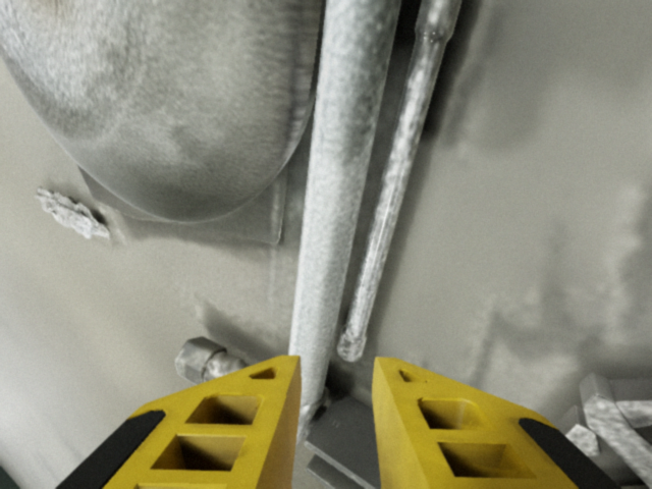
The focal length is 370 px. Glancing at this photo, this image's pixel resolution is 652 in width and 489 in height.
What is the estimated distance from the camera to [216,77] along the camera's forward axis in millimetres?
129

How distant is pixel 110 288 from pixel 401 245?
305 millimetres

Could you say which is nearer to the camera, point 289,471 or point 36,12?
point 289,471

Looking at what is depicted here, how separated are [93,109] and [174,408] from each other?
0.465 ft

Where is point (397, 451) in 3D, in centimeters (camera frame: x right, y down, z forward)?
(1.3, 3.7, 6.6)

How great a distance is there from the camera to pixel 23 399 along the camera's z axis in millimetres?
887

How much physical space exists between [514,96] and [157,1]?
117mm

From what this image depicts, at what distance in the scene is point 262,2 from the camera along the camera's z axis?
116mm

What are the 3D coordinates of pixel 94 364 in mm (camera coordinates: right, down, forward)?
(-298, 154, 478)

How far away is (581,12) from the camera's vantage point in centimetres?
10.4

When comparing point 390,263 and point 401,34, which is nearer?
point 401,34

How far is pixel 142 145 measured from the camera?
0.16 meters

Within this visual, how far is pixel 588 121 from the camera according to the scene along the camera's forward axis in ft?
0.37

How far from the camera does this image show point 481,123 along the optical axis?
0.424 ft

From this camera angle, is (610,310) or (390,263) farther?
(390,263)

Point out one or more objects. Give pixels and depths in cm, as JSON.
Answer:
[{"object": "small crumpled whitish fragment", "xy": [51, 202], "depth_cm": 30.9}, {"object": "long pin punch", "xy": [421, 72], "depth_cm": 12.2}]

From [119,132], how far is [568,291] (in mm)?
187

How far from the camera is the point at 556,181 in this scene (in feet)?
0.41
